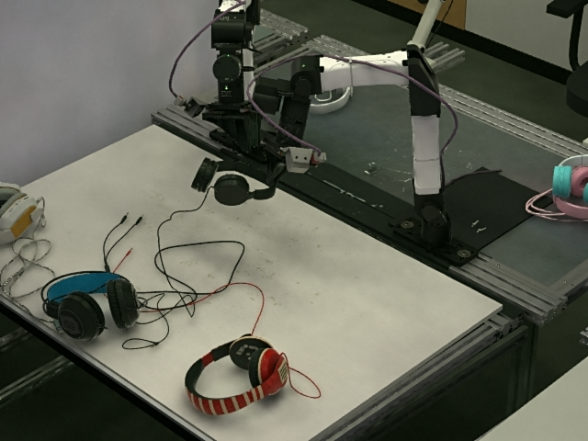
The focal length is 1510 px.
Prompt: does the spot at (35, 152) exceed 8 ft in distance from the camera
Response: yes

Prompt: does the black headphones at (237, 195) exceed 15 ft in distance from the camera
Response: no

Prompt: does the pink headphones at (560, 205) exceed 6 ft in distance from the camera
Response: yes

